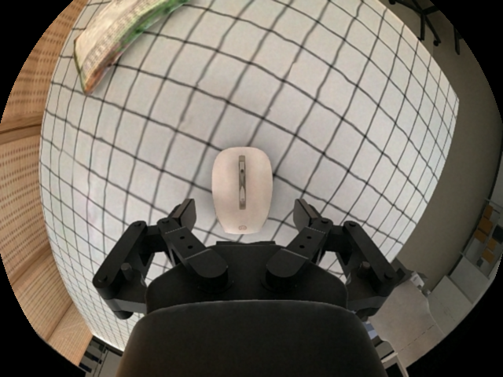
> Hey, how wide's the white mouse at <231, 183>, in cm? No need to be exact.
6
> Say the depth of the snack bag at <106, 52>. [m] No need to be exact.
0.10
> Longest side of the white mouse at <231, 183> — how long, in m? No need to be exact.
0.09
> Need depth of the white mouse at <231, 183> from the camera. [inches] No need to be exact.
6
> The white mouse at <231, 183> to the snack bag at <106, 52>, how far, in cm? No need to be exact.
20
